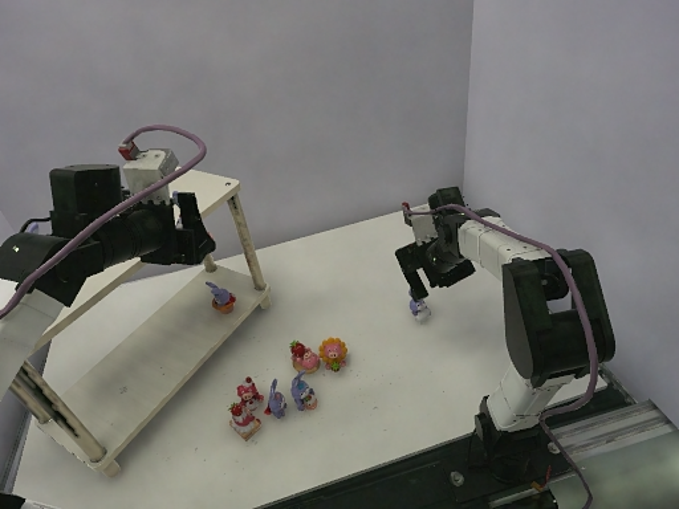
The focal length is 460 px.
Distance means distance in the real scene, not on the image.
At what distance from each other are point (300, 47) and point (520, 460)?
3.060ft

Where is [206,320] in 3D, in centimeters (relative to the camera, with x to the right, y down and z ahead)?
(-29.8, 14.7, 103.9)

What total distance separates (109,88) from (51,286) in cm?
70.0

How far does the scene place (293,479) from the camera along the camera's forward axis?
0.803m

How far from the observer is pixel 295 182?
125.1cm

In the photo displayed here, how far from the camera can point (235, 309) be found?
3.459 feet

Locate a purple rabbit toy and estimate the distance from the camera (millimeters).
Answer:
[279, 398], 876 millimeters

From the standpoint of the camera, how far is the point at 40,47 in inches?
36.87

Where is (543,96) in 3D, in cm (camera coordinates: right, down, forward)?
(40.7, -31.6, 92.7)

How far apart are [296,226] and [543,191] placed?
25.80 inches

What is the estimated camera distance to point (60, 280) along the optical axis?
1.572ft

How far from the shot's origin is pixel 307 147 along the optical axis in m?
1.200

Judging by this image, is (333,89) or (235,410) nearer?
(235,410)

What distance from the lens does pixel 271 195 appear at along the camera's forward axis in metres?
1.257

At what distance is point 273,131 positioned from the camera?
115.4cm

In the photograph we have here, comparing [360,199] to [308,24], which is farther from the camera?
[360,199]

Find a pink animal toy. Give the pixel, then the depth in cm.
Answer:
(337, 355), 94.9 cm

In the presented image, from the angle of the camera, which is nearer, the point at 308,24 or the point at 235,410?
the point at 235,410

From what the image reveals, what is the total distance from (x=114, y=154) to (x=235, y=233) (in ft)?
1.188
